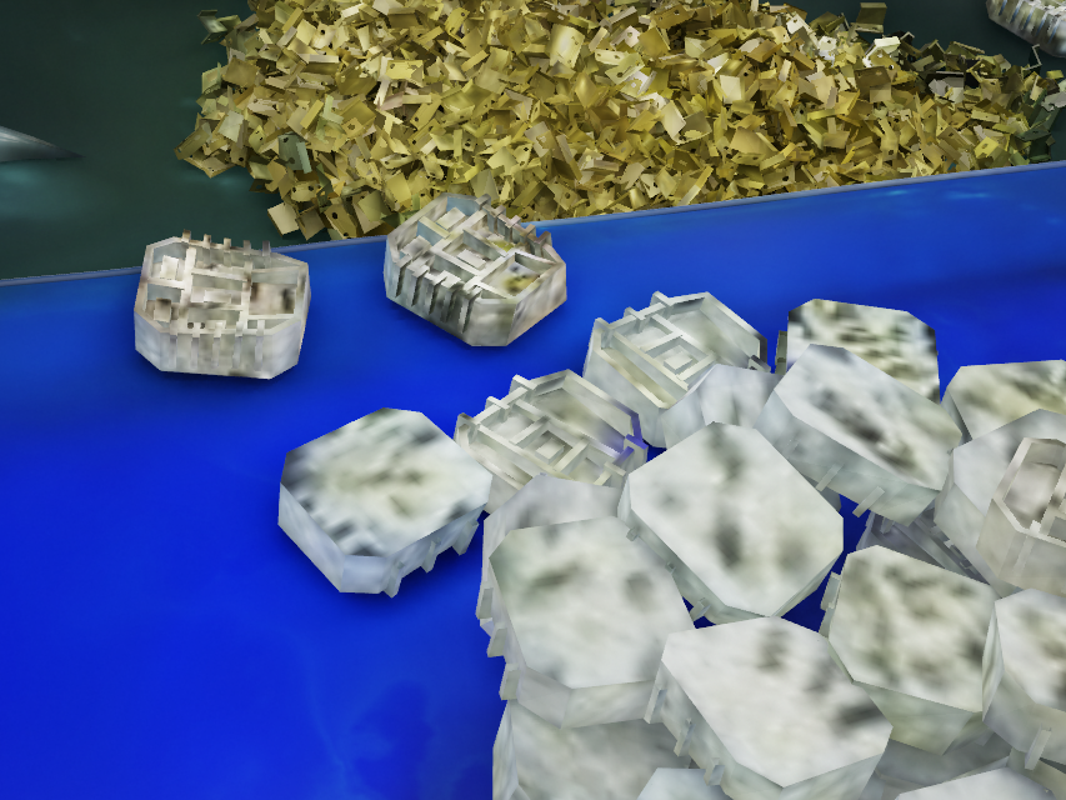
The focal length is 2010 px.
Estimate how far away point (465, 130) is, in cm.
66.1
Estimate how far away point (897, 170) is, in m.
0.686
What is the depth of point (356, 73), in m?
0.668
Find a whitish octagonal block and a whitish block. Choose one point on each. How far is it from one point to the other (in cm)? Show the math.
Whitish octagonal block: pixel (334, 490), depth ≈ 50.1 cm
Whitish block: pixel (475, 250), depth ≈ 58.5 cm
Gap across the image ≈ 7.5 cm
Depth gap = 58.5 - 50.1 = 8.4 cm
Distance = √(gap across the image² + depth gap²) = √(7.5² + 8.4²) = 11.3 cm
